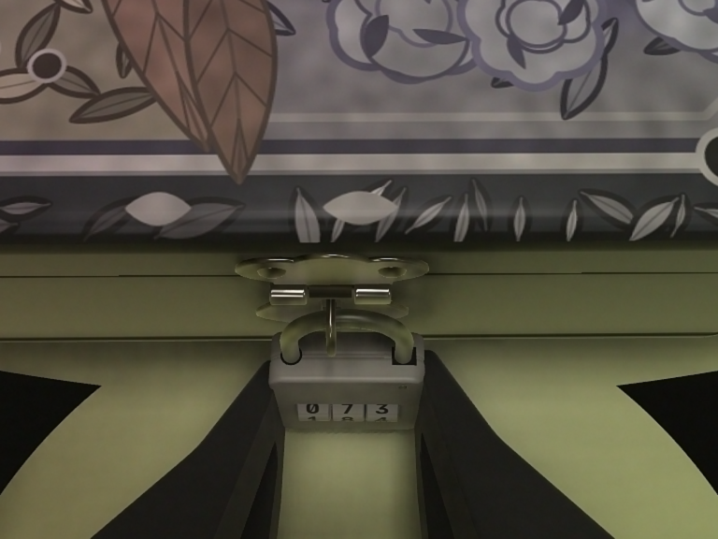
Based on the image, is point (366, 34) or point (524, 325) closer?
point (366, 34)

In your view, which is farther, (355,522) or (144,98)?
(355,522)

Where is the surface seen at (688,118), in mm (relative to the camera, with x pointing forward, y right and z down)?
(80, 37, -17)

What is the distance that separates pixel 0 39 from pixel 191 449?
83mm

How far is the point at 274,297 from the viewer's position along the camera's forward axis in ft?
0.291

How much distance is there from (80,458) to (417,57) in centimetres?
10.1

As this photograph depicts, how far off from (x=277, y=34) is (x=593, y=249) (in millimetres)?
43

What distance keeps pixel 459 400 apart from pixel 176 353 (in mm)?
62

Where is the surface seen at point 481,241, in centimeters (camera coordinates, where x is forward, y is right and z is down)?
(7.8, 1.3, -0.3)

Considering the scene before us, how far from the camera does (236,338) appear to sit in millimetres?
140

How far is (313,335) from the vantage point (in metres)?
0.117

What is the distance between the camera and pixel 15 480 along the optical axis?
0.443 feet

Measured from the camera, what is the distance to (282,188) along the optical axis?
77 mm

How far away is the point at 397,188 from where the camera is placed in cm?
7.7

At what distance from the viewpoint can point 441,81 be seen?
0.264ft

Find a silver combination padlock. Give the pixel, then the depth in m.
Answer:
(374, 377), 0.114 m

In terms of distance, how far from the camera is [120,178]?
0.077m

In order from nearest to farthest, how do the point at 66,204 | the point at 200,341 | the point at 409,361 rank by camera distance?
the point at 66,204, the point at 409,361, the point at 200,341
